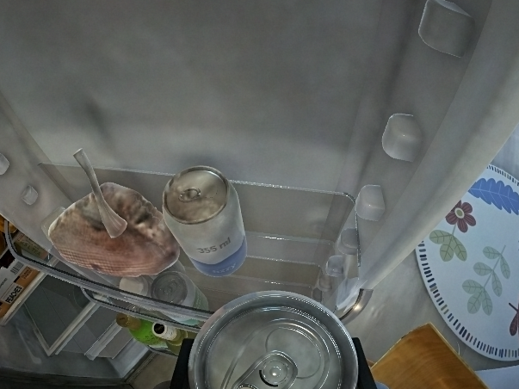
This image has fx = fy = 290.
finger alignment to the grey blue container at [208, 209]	46mm to the left, 28mm up.
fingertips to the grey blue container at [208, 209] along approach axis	103mm.
